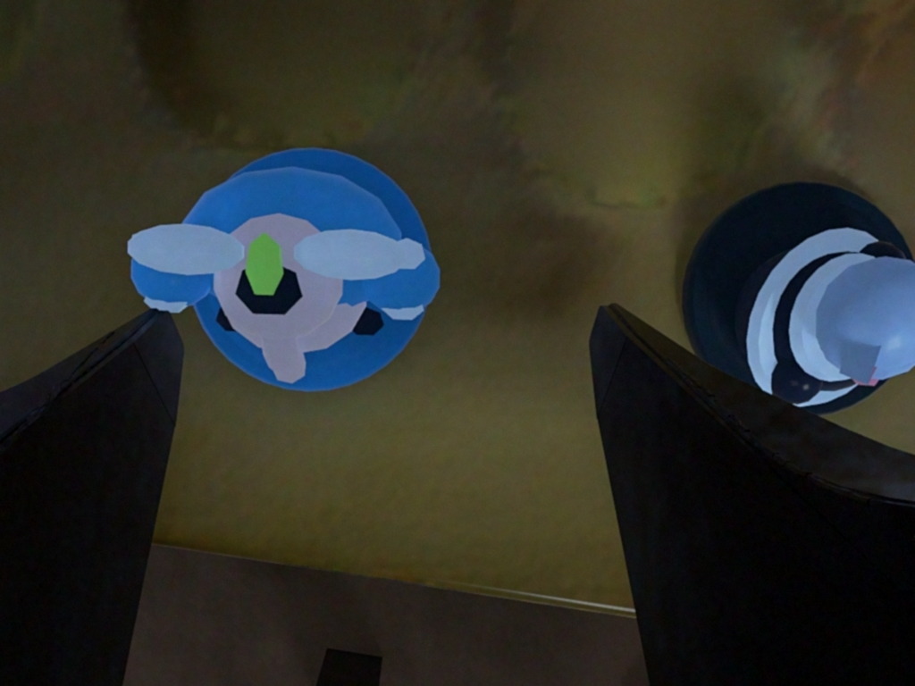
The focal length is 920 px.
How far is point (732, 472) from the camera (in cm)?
9.3
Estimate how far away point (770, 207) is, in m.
0.174
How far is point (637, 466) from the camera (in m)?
0.127
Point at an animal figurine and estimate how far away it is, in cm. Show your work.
Position in the image: (292, 268)
Endpoints: (234, 177), (325, 348)
Size in pixels = √((325 - 234)² + (348 - 177)²) = 194 px
Physical size ≈ 3.1 cm
Depth = focal length · physical size / size in pixels = 920 · 3.1 / 194 = 14.7 cm
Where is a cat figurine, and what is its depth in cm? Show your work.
Position in the image: (818, 338)
Endpoints: (805, 241), (855, 385)
Size in pixels = √((855 - 805)² + (385 - 241)²) = 152 px
Physical size ≈ 2.6 cm
Depth = focal length · physical size / size in pixels = 920 · 2.6 / 152 = 15.7 cm
